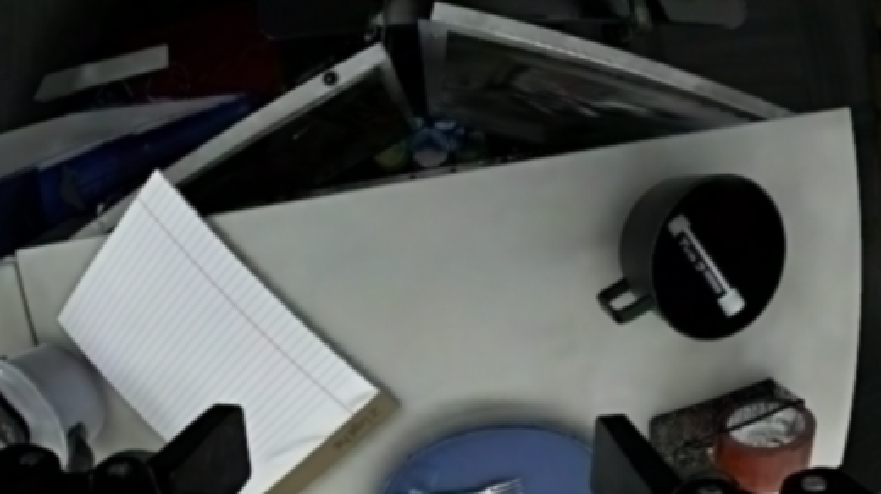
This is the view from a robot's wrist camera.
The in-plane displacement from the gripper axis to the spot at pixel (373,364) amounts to 6.3 cm left and 7.5 cm down.
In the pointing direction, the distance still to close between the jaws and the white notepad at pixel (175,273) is 26.8 cm.
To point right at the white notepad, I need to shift 24.1 cm left and 0.0 cm up.
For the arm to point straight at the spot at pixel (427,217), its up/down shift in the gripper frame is 5.4 cm up.
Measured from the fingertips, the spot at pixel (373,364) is 30.6 cm away.
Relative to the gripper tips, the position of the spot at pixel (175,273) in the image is higher.
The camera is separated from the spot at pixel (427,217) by 40.1 cm.
